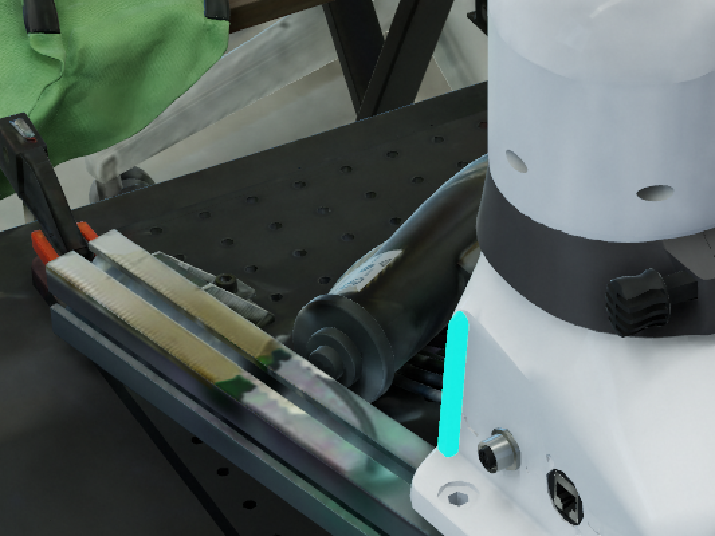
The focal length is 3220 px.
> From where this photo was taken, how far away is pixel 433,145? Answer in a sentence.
Along the camera's viewing axis, pixel 433,145 is 1.57 m out.
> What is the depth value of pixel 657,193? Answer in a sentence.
As far as I can tell, pixel 657,193 is 1.17 m from the camera.
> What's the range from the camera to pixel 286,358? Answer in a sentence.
The z-distance from the camera to pixel 286,358 is 1.37 m.
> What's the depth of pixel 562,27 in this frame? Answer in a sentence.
The estimated depth of pixel 562,27 from the camera is 1.15 m.
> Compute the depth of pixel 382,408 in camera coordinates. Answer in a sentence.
The camera sees pixel 382,408 at a depth of 1.41 m.
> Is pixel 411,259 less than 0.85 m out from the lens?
no
